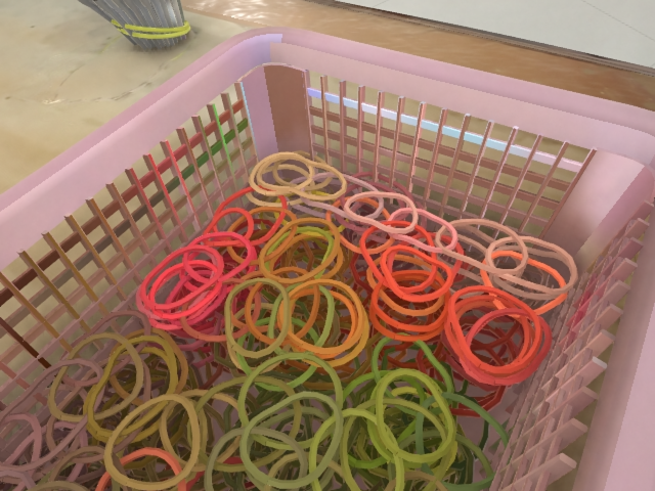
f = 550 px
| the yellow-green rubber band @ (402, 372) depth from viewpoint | 6 inches |
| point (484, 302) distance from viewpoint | 7 inches |
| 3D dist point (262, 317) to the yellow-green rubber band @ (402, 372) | 2 inches |
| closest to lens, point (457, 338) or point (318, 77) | point (457, 338) |
